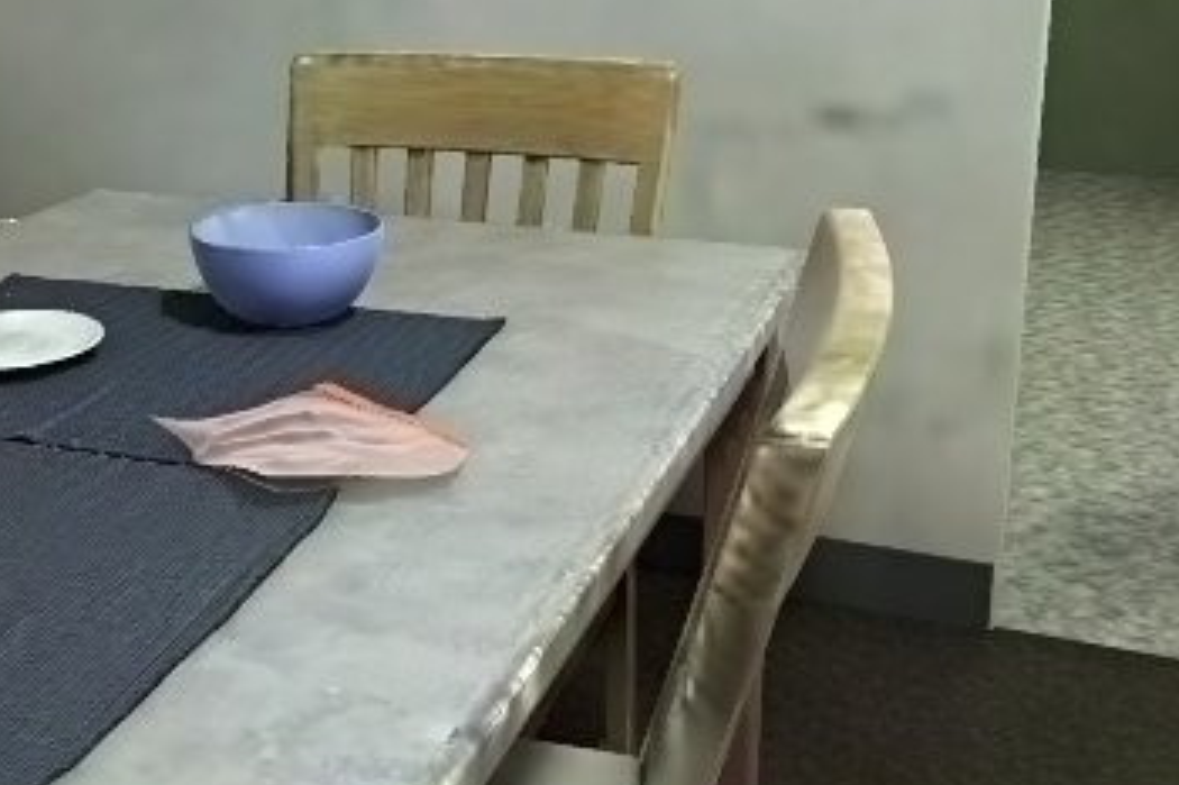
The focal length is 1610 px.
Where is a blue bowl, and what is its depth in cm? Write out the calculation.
Location: (254, 274)
Edges: (196, 264), (377, 264)
Apparent size = 377 - 196 = 181 px
Physical size ≈ 13.6 cm
Distance = focal length * physical size / apparent size = 1610 * 13.6 / 181 = 121.0 cm
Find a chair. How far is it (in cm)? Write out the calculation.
Location: (486, 85)
Edges: (290, 125), (673, 149)
Apparent size = sqrt((673 - 290)^2 + (149 - 125)^2) = 384 px
Physical size ≈ 41.3 cm
Distance = focal length * physical size / apparent size = 1610 * 41.3 / 384 = 173.2 cm
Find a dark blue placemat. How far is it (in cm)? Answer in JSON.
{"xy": [109, 560], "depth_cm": 84.5}
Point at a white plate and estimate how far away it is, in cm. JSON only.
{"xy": [58, 331], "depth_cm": 121.0}
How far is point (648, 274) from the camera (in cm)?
136.8
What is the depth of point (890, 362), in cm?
226.1
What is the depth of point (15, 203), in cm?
284.4
